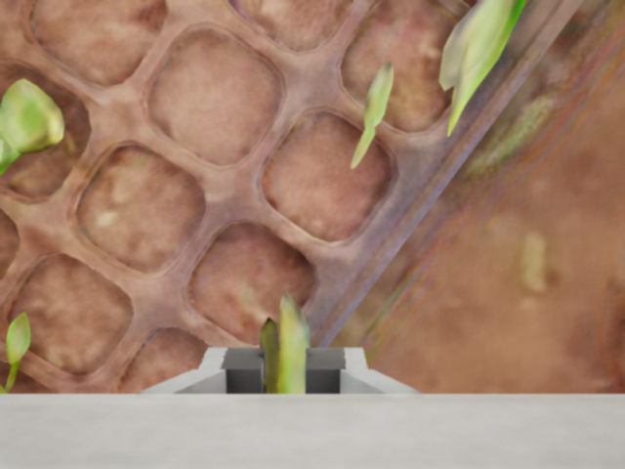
the small pale green plant seen at (26, 117) distance from viewpoint:
20 cm
the small green leaf seen at (14, 343) camera distance:
21 cm
depth of the pointed loose leaf seen at (460, 56):
20 cm
the small pale green plant seen at (26, 117) → the pointed loose leaf seen at (460, 56) length:
13 cm
camera range to the surface at (385, 86):
20 cm
the surface at (272, 250) camera depth:
22 cm
depth gap the surface at (203, 257) vs the surface at (265, 417):
11 cm
front-most of the surface at (109, 16), the surface at (22, 442):
the surface at (22, 442)
